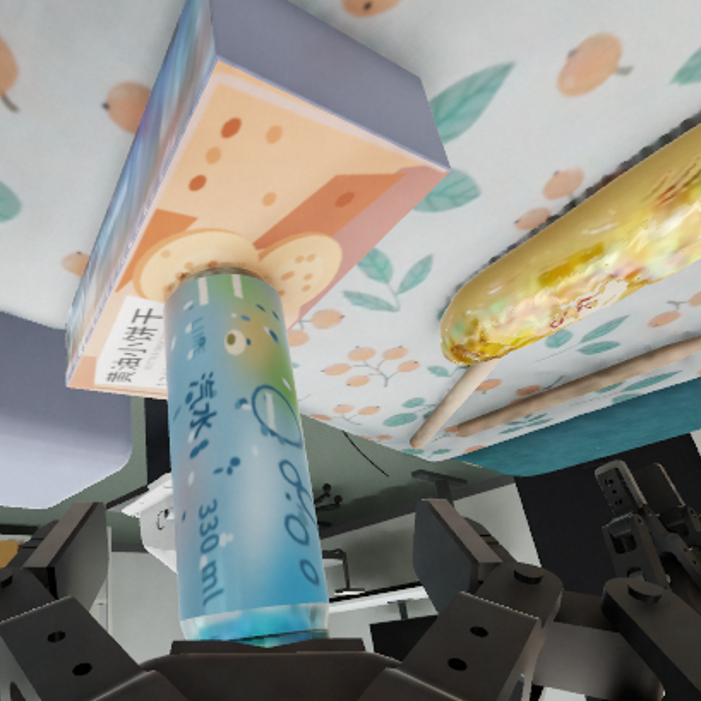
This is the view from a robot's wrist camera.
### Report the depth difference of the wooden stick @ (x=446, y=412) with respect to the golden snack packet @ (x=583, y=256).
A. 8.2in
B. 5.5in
A

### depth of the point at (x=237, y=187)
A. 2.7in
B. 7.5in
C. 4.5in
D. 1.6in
B

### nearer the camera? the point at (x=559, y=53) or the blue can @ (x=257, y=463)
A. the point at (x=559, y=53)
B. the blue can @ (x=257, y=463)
B

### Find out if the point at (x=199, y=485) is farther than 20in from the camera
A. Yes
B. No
B

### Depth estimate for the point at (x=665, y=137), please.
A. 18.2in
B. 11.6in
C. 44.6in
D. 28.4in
B

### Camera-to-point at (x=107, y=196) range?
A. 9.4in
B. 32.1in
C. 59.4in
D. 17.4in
A

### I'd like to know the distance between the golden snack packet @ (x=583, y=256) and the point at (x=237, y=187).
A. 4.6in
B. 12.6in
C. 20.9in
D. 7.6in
D

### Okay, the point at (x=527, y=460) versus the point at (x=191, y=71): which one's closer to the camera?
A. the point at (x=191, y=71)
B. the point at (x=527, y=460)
A

